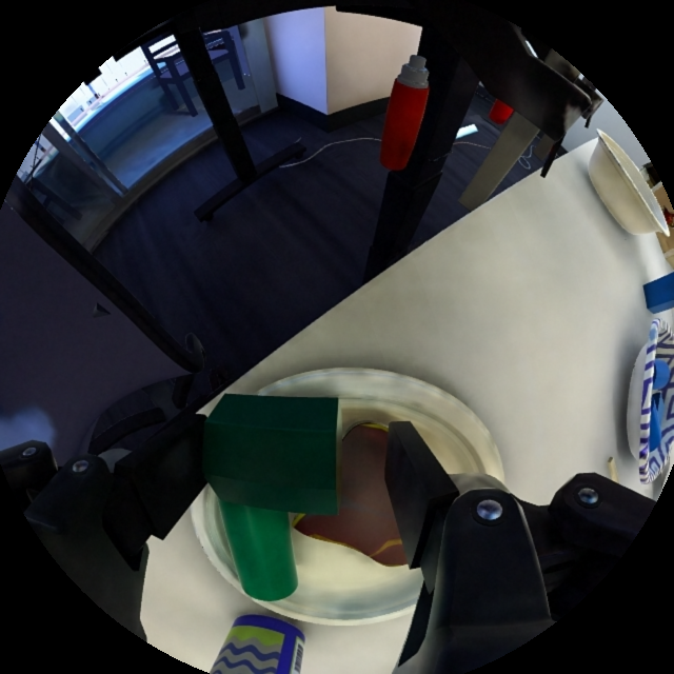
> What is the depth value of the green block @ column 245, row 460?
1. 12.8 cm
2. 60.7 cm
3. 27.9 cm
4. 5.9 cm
4
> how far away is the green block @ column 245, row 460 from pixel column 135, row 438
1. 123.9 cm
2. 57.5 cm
1
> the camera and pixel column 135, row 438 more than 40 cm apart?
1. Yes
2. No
1
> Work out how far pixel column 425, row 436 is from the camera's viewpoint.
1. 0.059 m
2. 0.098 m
2
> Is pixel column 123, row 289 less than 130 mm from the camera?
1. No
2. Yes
1
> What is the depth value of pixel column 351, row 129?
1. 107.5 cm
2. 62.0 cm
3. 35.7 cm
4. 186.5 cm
1
